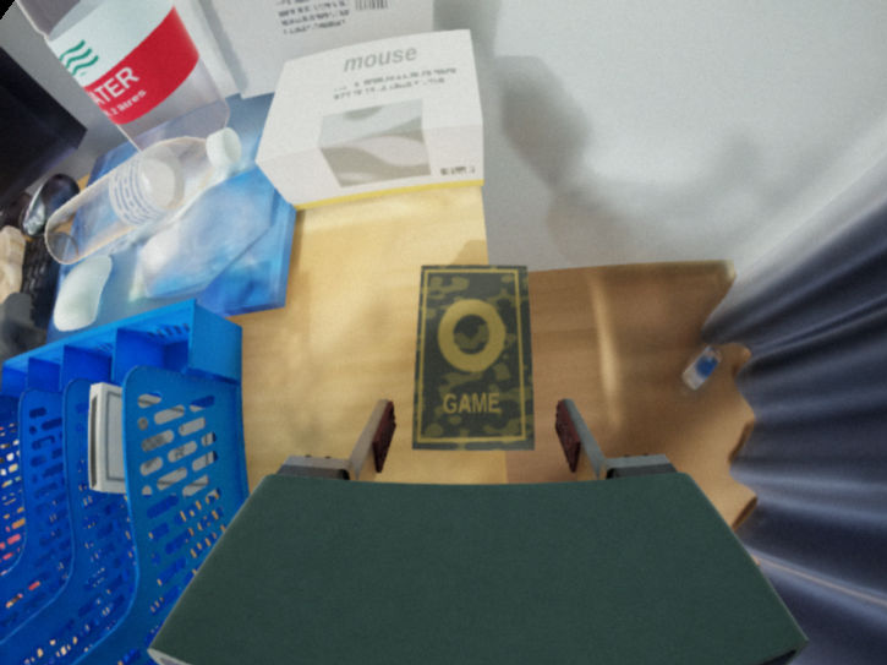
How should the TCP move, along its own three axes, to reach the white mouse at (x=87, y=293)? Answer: left by 0.316 m, up by 0.071 m, forward by 0.041 m
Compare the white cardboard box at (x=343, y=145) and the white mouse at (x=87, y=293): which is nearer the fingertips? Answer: white cardboard box
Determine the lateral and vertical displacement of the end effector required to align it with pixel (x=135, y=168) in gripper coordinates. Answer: left by 0.262 m, up by 0.162 m
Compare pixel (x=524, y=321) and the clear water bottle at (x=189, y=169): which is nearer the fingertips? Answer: pixel (x=524, y=321)
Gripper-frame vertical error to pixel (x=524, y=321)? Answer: up by 0.044 m
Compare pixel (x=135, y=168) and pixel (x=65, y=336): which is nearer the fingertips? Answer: pixel (x=135, y=168)
